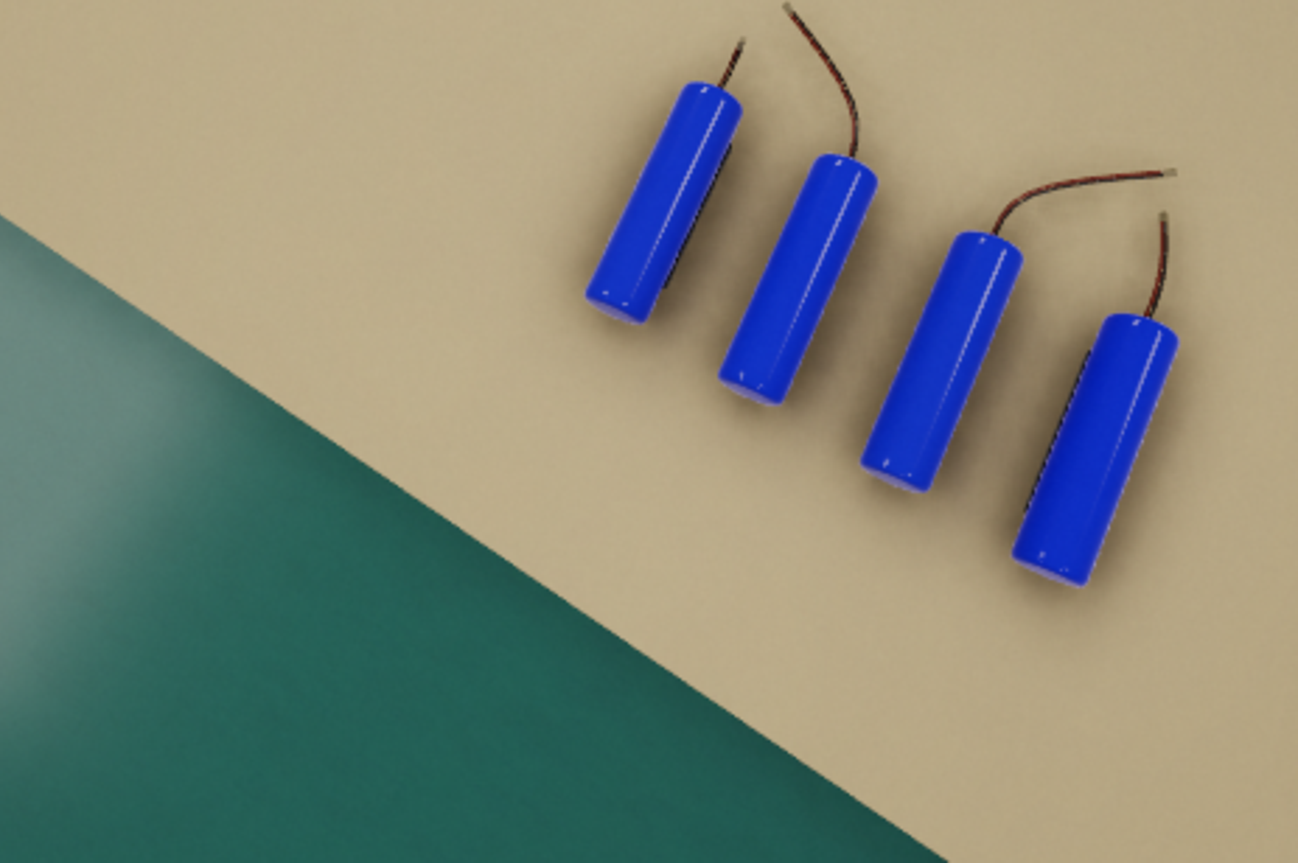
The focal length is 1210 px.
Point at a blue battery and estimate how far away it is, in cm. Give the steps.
Position in the image: (685, 194)
Edge pixels: (613, 316), (745, 40)
Apparent span = sqrt((745 - 613)^2 + (316 - 40)^2) = 306 px
Actual span: about 7.8 cm
Distance from the camera = focal length * actual span / apparent span = 1210 * 7.8 / 306 = 30.8 cm
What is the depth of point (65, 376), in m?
0.36
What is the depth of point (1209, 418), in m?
0.29
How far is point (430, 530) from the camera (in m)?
0.33
